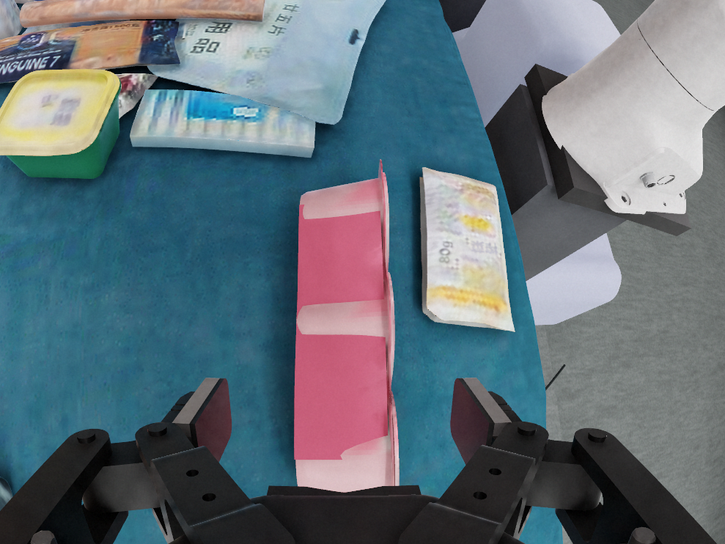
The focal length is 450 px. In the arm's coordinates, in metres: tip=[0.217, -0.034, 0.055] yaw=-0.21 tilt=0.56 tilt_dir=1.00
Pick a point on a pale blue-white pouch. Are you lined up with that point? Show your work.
Pale blue-white pouch: pixel (243, 60)
Going straight down, the gripper lands at: (305, 416)
Gap right in the picture: about -0.059 m
Gap up in the picture: about 0.285 m
Picture right, in the arm's axes = (cos(yaw), sin(yaw)) = (cos(-0.21), sin(-0.21)) = (0.978, -0.208)
Picture up, in the arm's axes = (-sin(yaw), cos(yaw)) = (0.208, 0.978)
Move = gap right * picture right + gap up * picture up = -0.059 * (0.978, -0.208) + 0.285 * (0.208, 0.978) = (0.002, 0.291) m
New position = tip + move = (0.217, -0.034) + (0.002, 0.291) = (0.219, 0.257) m
Length of the move = sqrt(0.002^2 + 0.291^2) = 0.291 m
Lined up (within 0.02 m)? 0.291 >= 0.02, so no
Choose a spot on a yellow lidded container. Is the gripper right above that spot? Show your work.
Yellow lidded container: pixel (58, 141)
Going straight down, the gripper lands at: (305, 416)
Gap right in the picture: about -0.168 m
Gap up in the picture: about 0.159 m
Picture right, in the arm's axes = (cos(yaw), sin(yaw)) = (cos(-0.21), sin(-0.21)) = (0.978, -0.208)
Picture up, in the arm's axes = (-sin(yaw), cos(yaw)) = (0.208, 0.978)
Move = gap right * picture right + gap up * picture up = -0.168 * (0.978, -0.208) + 0.159 * (0.208, 0.978) = (-0.131, 0.190) m
New position = tip + move = (0.217, -0.034) + (-0.131, 0.190) = (0.086, 0.156) m
Length of the move = sqrt((-0.131)^2 + 0.190^2) = 0.231 m
Lined up (within 0.02 m)? 0.231 >= 0.02, so no
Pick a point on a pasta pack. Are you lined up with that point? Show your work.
Pasta pack: pixel (40, 46)
Going straight down, the gripper lands at: (305, 416)
Gap right in the picture: about -0.252 m
Gap up in the picture: about 0.303 m
Picture right, in the arm's axes = (cos(yaw), sin(yaw)) = (cos(-0.21), sin(-0.21)) = (0.978, -0.208)
Picture up, in the arm's axes = (-sin(yaw), cos(yaw)) = (0.208, 0.978)
Move = gap right * picture right + gap up * picture up = -0.252 * (0.978, -0.208) + 0.303 * (0.208, 0.978) = (-0.183, 0.349) m
New position = tip + move = (0.217, -0.034) + (-0.183, 0.349) = (0.034, 0.315) m
Length of the move = sqrt((-0.183)^2 + 0.349^2) = 0.394 m
Lined up (within 0.02 m)? 0.394 >= 0.02, so no
